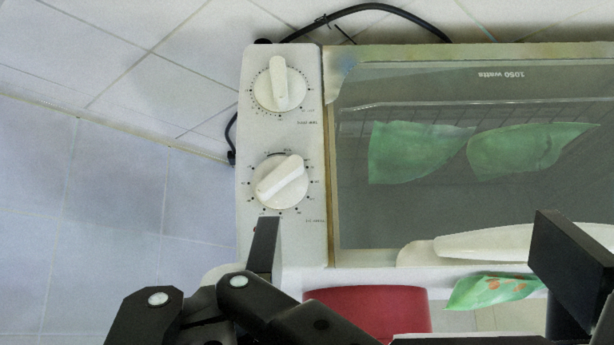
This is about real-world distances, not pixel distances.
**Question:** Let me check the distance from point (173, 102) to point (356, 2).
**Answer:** roughly 234 mm

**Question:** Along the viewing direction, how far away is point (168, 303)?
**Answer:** roughly 104 mm

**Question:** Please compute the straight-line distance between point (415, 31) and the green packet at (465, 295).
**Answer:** roughly 219 mm

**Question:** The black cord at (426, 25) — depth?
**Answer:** roughly 377 mm

